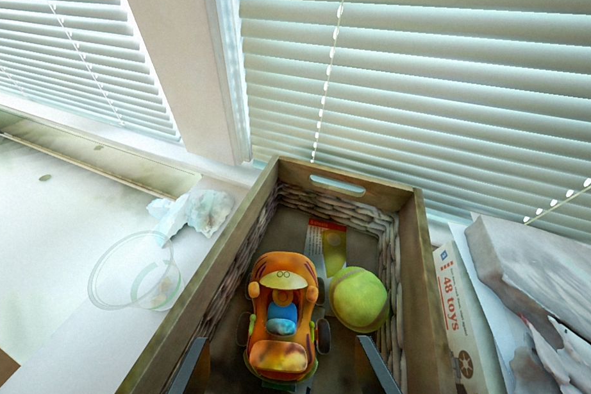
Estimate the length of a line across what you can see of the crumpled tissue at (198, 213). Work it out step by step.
Real size: about 16.5 cm
Edge pixels: (150, 214), (229, 213)
Size in pixels = sqrt((229 - 150)^2 + (214 - 213)^2) = 79 px
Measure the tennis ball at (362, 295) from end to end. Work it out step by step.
Real size: about 6.0 cm
Edge pixels: (339, 319), (379, 279)
Size in pixels = sqrt((379 - 339)^2 + (319 - 279)^2) = 57 px
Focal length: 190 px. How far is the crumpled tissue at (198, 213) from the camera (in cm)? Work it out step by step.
Depth = focal length * real size / size in pixels = 190 * 16.5 / 79 = 39.7 cm
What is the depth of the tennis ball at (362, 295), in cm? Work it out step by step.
Depth = focal length * real size / size in pixels = 190 * 6.0 / 57 = 20.0 cm
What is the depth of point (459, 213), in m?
0.30
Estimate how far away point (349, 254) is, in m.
0.29
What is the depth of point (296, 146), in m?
0.34
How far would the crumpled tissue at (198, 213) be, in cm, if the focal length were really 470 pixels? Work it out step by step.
Depth = focal length * real size / size in pixels = 470 * 16.5 / 79 = 98.2 cm
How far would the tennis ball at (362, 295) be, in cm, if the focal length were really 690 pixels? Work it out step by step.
Depth = focal length * real size / size in pixels = 690 * 6.0 / 57 = 72.6 cm
